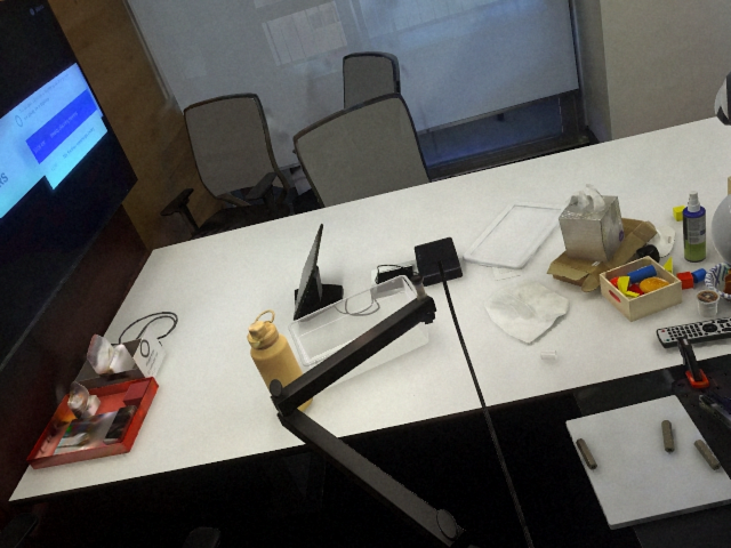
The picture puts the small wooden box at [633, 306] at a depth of 5 ft.
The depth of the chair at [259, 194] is 10 ft.
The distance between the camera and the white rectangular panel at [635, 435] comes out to 4 ft.
